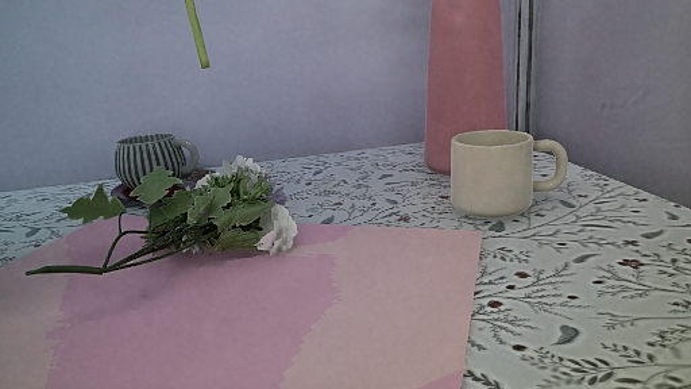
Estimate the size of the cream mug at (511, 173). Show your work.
Real size ~ 13.1 cm
Edge pixels: (450, 173), (566, 173)
Size in the image = 566 - 450 = 116 px
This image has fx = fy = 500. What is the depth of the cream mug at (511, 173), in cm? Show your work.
Depth = focal length * real size / size in the image = 500 * 13.1 / 116 = 56.5 cm
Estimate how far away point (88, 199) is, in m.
0.48
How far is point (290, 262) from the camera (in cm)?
48.7
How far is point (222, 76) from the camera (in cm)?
87.2
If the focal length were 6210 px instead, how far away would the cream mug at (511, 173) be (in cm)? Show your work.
Depth = focal length * real size / size in the image = 6210 * 13.1 / 116 = 701.3 cm
